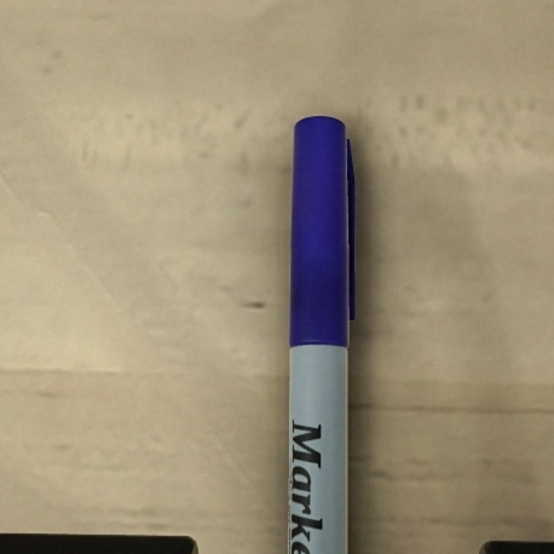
How far does the camera sit from the blue marker located at <307, 508>, in centimetres? Tell me briefly. Roughly 15.3 cm from the viewpoint.
How far into the scene is the spot at pixel <327, 109>, counting from the camera, in centimetres? Tell me briefly. It's about 18.9 cm away.
Say how far the spot at pixel <327, 109> is from the blue marker located at <307, 508>. Give it in centimetres. Tell me briefly. Somewhere around 8.7 cm.
is the camera less than 7 cm away from the spot at pixel <426, 540>
(yes/no) no
Find the real distance, not the image one, between the spot at pixel <226, 548> and the spot at pixel <426, 540>. Give it in centimetres. Tell me briefly. My estimate is 3.9 cm.
